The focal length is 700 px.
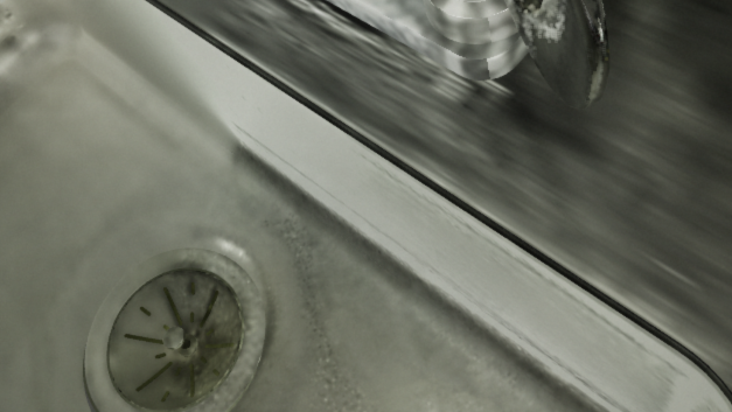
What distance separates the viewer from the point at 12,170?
487 millimetres

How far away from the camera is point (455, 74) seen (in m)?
0.25

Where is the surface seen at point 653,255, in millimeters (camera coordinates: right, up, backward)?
(84, -14, -206)

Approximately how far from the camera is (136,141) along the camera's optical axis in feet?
1.54

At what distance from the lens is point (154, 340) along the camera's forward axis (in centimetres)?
42.4

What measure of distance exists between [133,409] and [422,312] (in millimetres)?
172

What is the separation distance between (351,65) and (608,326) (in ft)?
0.42

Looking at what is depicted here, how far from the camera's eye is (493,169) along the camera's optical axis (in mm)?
231

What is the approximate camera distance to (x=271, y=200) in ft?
1.37

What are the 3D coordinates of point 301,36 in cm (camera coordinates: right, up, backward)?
(-2.5, 6.7, -27.8)

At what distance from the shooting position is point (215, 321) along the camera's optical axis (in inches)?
16.50

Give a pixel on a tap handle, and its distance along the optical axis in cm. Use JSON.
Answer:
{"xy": [576, 75], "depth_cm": 13.9}

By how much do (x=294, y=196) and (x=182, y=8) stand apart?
0.445ft

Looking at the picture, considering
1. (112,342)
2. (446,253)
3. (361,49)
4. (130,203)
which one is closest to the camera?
(361,49)

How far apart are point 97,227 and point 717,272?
369 millimetres

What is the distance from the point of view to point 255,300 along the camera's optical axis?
404mm

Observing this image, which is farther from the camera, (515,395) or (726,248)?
(515,395)

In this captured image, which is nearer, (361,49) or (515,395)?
(361,49)
